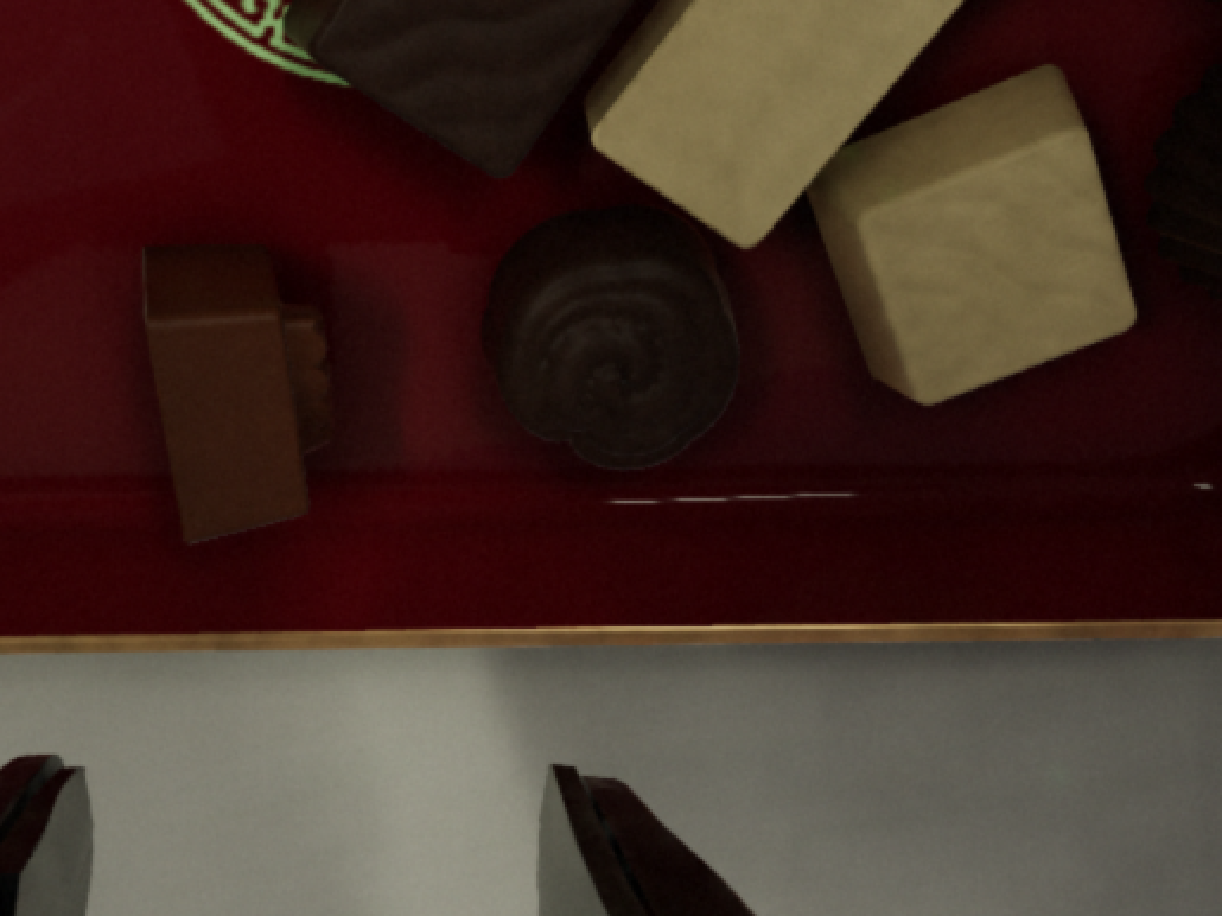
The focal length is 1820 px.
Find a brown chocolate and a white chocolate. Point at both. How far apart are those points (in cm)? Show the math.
Brown chocolate: at (255, 404), depth ≈ 18.5 cm
White chocolate: at (824, 17), depth ≈ 17.5 cm
Offset across the image ≈ 6.6 cm
Depth offset = 18.5 − 17.5 = 1.0 cm
Total distance = √(offset across the image² + depth offset²) = √(6.6² + 1.0²) = 6.7 cm
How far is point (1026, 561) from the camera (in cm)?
20.8
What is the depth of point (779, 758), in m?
0.238
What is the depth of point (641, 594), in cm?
20.5
